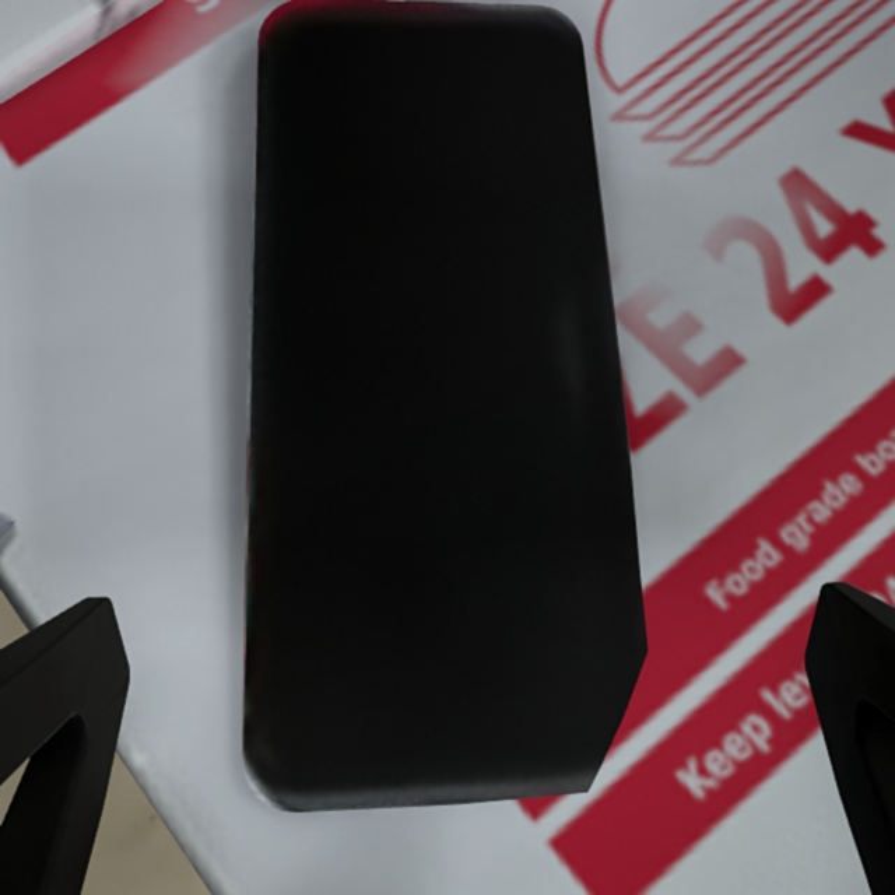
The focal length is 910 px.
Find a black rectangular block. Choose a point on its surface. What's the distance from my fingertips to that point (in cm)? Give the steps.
Where the fingertips would meet: at (466, 626), depth ≈ 11.9 cm
Black rectangular block: at (504, 411), depth ≈ 18.7 cm
Ahead = object depth - fingertip depth = 18.7 - 11.9 = 6.8 cm
Right of the fingertips ≈ 0.9 cm
Down from the fingertips ≈ -3.1 cm
Straight-line distance = √(ahead² + right² + down²) = √(6.8² + 0.9² + (-3.1)²) = 7.5 cm
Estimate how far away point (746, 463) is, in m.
0.189
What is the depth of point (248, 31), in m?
0.213
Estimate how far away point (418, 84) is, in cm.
20.2
